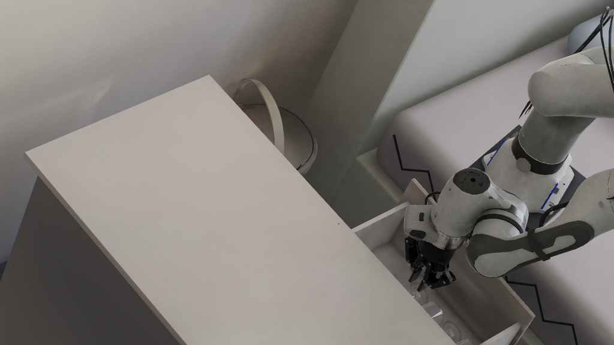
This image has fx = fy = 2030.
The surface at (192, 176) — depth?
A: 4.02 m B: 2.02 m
A
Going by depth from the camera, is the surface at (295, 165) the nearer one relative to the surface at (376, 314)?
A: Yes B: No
B
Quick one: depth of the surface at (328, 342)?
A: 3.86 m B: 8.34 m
A
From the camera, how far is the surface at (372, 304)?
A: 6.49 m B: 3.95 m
B
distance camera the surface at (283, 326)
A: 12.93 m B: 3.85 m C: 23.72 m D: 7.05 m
B
